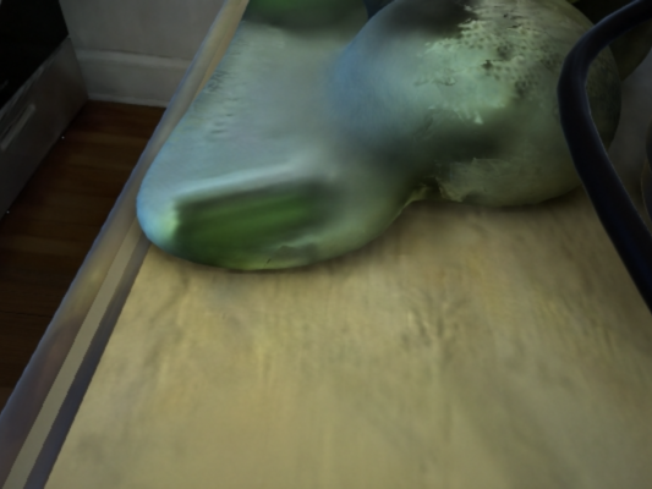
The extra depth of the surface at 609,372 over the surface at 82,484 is 2.4 centimetres.
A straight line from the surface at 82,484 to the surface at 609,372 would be 11.5 centimetres long.
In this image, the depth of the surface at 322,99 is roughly 17.3 centimetres.
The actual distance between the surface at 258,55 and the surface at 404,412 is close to 14.2 centimetres.
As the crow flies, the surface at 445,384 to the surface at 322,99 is 10.1 centimetres.
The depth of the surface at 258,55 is 19.4 centimetres.
